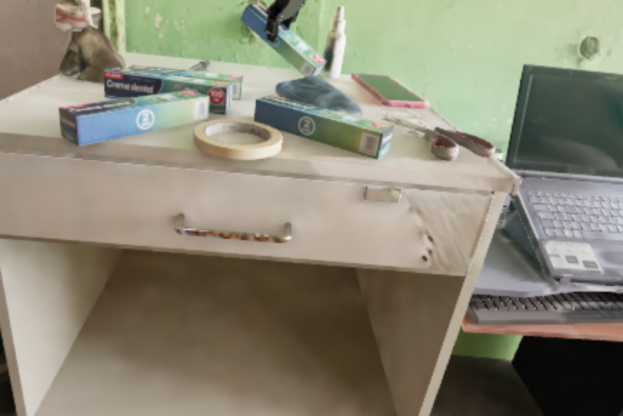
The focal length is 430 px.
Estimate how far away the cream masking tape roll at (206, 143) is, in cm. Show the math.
Physical size ≈ 10.2 cm
Opposite edges: (192, 139), (281, 139)
Size in the image = 281 − 192 = 89 px
Depth = focal length × physical size ÷ size in the image = 430 × 10.2 ÷ 89 = 49.3 cm
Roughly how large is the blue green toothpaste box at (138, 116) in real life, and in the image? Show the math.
Physical size ≈ 18.4 cm
Opposite edges: (60, 128), (208, 106)
Size in the image = √((208 − 60)² + (128 − 106)²) = 150 px
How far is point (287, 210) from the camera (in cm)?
51.5
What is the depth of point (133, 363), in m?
0.814
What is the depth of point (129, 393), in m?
0.756
